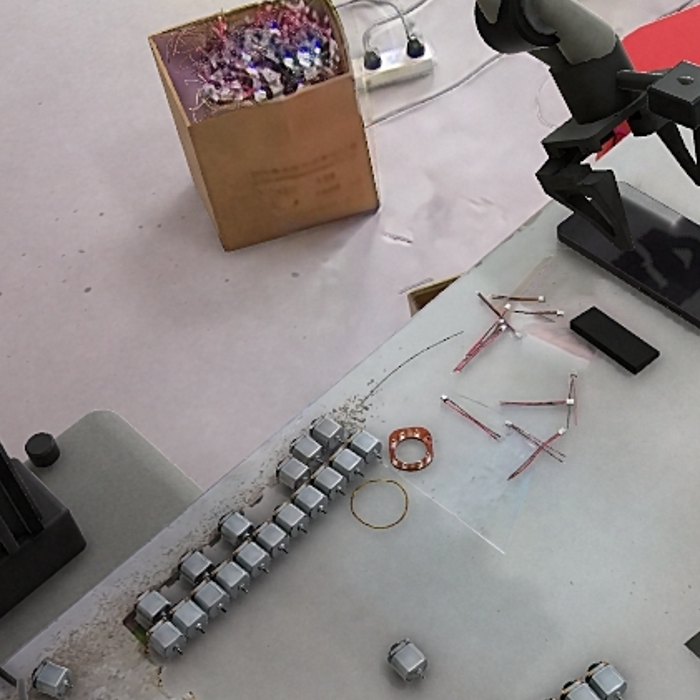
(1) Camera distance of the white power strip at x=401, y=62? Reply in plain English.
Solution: Seen from the camera, the white power strip at x=401, y=62 lies at a depth of 2470 millimetres.
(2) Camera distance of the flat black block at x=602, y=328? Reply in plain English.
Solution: Seen from the camera, the flat black block at x=602, y=328 lies at a depth of 1029 millimetres.
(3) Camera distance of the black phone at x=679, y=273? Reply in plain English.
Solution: Seen from the camera, the black phone at x=679, y=273 lies at a depth of 1047 millimetres.
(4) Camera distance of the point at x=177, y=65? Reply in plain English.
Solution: Seen from the camera, the point at x=177, y=65 lies at a depth of 2117 millimetres.
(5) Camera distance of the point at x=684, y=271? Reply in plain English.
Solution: Seen from the camera, the point at x=684, y=271 lies at a depth of 1048 millimetres.
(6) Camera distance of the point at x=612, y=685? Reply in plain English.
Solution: Seen from the camera, the point at x=612, y=685 lies at a depth of 837 millimetres.
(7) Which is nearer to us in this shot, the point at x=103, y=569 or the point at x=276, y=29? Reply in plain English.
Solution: Looking at the point at x=103, y=569 and the point at x=276, y=29, the camera sits closer to the point at x=103, y=569.
